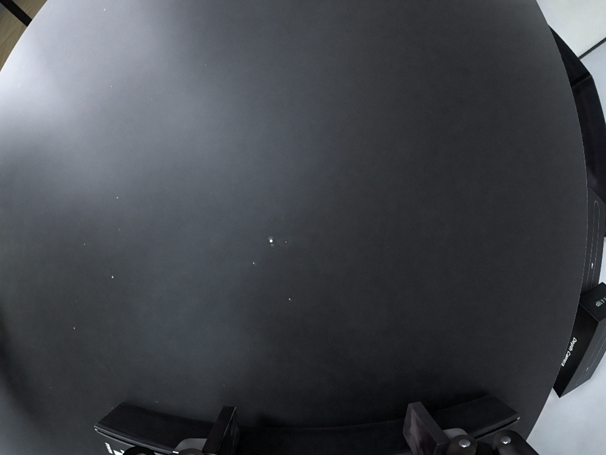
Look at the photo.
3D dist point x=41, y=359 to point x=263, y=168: 23.1 centimetres
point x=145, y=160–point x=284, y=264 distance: 9.7 centimetres
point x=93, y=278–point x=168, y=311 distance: 5.7 centimetres
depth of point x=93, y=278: 12.1 centimetres
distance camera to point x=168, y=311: 12.1 centimetres
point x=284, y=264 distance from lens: 12.4 centimetres
